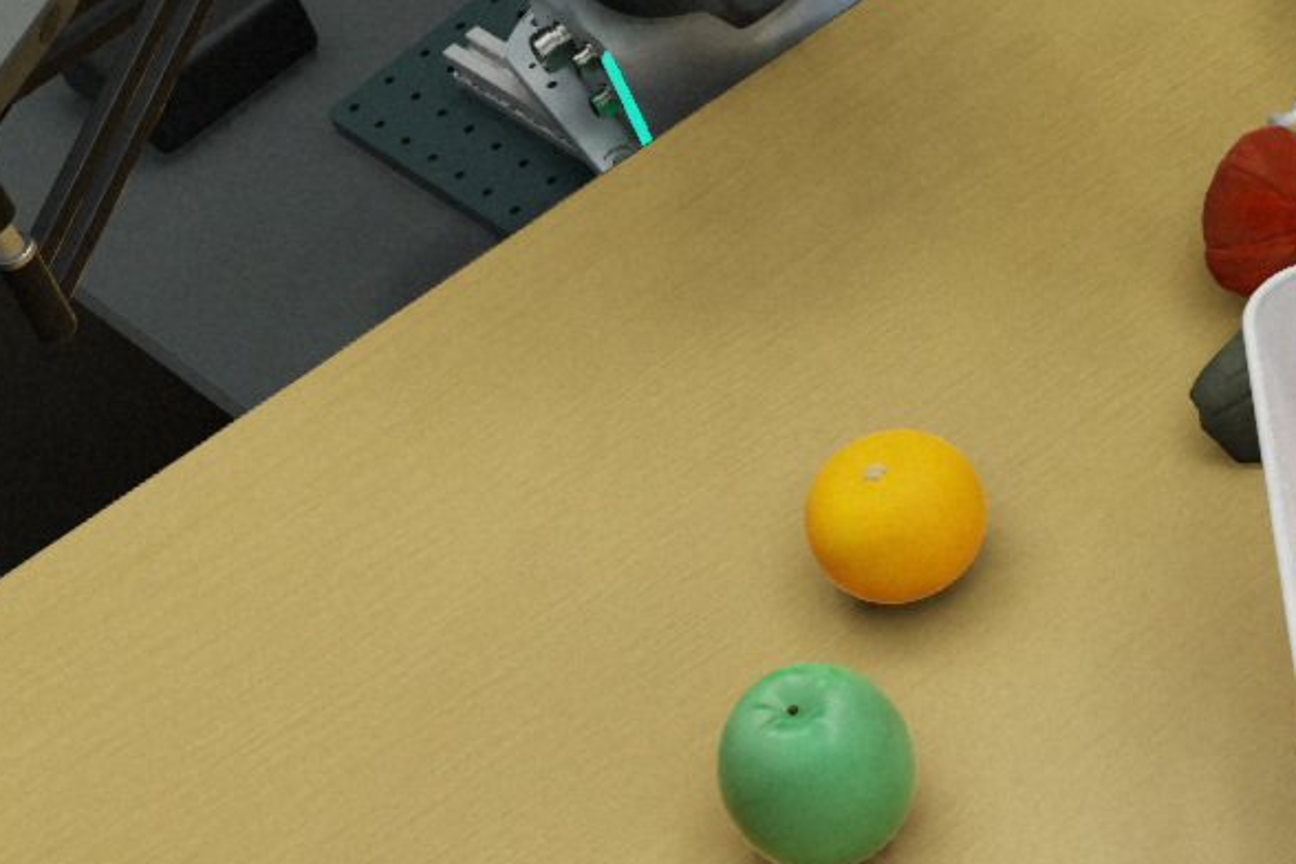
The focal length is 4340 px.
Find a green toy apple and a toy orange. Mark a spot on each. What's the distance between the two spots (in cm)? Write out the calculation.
Green toy apple: pixel (781, 748), depth ≈ 170.1 cm
Toy orange: pixel (867, 501), depth ≈ 181.2 cm
Gap across the image ≈ 8.7 cm
Depth gap = 181.2 − 170.1 = 11.1 cm
Distance = √(gap across the image² + depth gap²) = √(8.7² + 11.1²) = 14.1 cm
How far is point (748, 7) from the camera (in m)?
2.14
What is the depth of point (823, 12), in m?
2.18
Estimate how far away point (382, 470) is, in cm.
199.4
